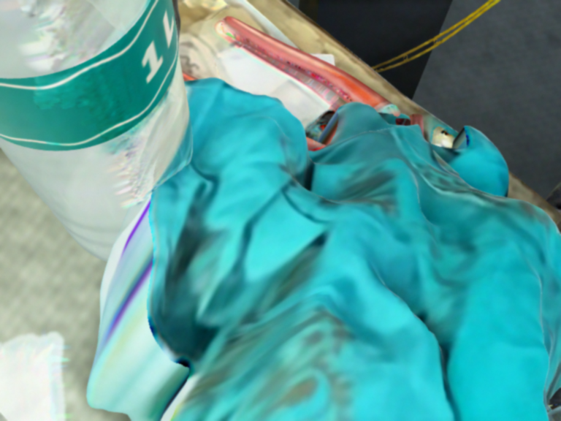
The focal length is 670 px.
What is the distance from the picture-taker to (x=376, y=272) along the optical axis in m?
0.248

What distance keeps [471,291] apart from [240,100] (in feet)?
0.439

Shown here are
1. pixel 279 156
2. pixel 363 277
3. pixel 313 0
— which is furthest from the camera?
pixel 313 0

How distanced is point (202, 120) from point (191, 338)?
93 millimetres

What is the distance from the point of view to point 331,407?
21.2 cm

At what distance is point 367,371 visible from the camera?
0.216 meters

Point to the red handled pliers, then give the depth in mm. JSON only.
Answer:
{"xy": [323, 73], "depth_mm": 378}

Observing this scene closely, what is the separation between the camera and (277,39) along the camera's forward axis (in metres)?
0.388

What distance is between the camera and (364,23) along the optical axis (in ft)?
2.367

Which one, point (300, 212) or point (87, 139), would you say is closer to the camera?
point (87, 139)

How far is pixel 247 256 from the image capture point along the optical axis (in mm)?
265

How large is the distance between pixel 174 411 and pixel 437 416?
0.323ft

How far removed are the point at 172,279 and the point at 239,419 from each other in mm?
67

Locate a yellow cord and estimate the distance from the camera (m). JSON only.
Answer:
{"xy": [447, 37], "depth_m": 0.662}

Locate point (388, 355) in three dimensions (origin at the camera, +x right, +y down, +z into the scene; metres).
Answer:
(0.036, 0.048, 0.223)

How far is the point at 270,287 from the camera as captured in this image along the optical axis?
268 millimetres

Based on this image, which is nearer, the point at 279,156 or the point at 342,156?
the point at 279,156

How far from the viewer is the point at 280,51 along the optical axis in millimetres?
384

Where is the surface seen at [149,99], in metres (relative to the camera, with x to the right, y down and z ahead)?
(-0.040, -0.034, 0.206)
